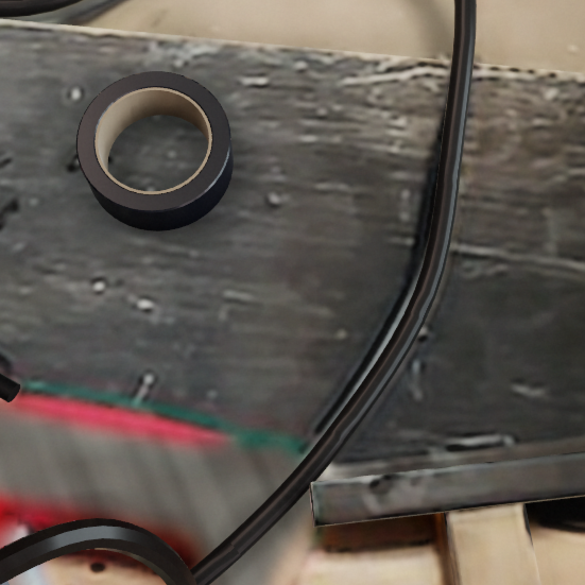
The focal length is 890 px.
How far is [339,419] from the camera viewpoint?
10.29 inches

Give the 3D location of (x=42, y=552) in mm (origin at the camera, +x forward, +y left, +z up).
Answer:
(190, 54, -56)

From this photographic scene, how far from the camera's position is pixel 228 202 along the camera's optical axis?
288mm

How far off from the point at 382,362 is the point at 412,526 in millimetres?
49

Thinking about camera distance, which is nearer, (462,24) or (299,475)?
(299,475)

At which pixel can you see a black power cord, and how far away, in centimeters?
(267, 515), 25.3 centimeters

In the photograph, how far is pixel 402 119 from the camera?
0.297m

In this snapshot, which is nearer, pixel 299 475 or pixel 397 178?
pixel 299 475

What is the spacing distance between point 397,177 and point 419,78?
37 mm

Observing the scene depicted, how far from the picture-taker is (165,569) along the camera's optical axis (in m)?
0.217

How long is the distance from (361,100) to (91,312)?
0.372 feet

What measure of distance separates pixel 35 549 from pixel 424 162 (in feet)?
0.567

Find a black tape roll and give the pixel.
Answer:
(132, 102)

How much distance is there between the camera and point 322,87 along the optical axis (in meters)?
0.300

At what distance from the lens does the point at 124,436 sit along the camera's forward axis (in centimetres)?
26.6

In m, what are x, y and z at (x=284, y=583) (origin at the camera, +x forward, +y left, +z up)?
(0.255, 0.002, -0.084)

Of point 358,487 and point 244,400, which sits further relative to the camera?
point 244,400

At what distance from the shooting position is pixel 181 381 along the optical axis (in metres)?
0.271

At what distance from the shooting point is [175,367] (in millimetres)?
272
